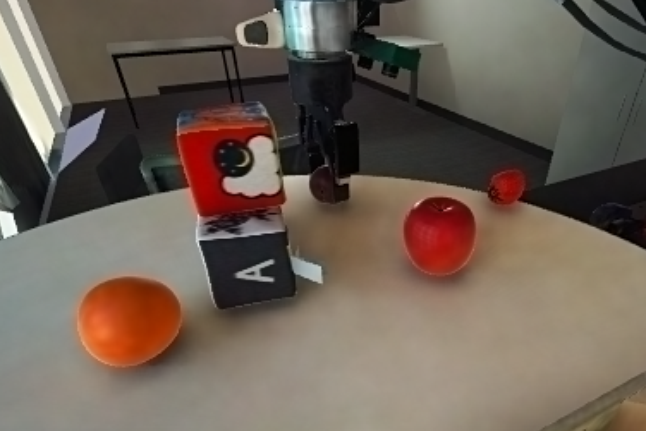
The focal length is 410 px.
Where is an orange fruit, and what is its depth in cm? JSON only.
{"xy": [129, 313], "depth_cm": 30.3}
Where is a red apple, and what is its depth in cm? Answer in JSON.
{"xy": [450, 237], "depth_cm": 39.6}
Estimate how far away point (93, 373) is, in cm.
33.6
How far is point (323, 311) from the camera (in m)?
0.397
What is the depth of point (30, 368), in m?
0.340
